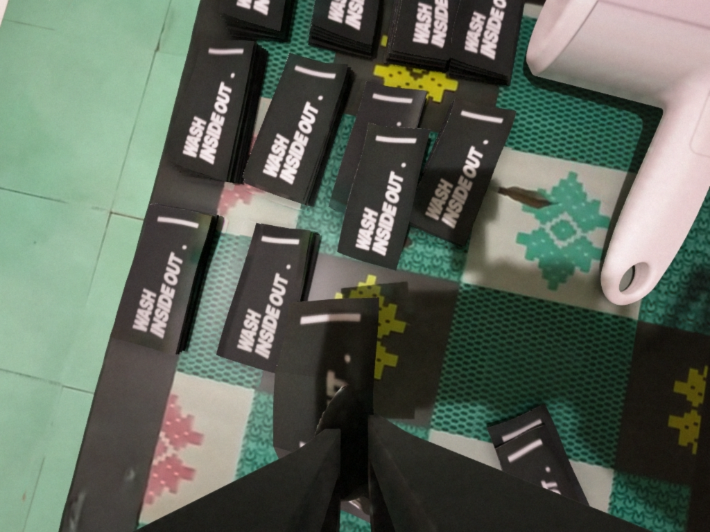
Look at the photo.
The depth of the spot at pixel column 358, row 445 is 75 mm.
From the lens, the spot at pixel column 185, row 220 is about 154 mm away.
From where the picture was taken, the spot at pixel column 87, row 476 is about 154 mm away.
The distance between the lens and the spot at pixel column 173, row 359 is 157 mm.
